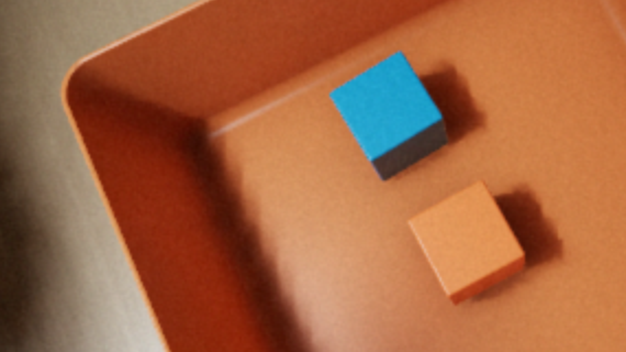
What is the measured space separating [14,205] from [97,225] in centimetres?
3.7

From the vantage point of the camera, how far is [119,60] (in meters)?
0.248

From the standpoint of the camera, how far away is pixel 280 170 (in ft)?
0.942

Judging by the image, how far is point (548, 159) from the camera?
26.0 cm

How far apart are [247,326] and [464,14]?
147 mm

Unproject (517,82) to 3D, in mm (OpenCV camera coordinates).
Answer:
(80, -37, 272)

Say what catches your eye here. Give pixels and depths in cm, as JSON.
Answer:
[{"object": "blue cube", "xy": [389, 122], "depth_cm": 24.8}]

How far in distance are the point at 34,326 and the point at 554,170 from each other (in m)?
0.211

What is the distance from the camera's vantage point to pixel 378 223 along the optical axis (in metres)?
0.271

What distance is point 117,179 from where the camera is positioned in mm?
239

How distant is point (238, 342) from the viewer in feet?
0.807

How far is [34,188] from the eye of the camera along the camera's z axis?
1.039 feet

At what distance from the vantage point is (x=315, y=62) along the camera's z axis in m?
0.288

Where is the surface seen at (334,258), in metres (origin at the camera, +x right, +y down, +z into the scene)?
(0.009, 0.031, 0.271)

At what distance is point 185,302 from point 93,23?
0.500ft
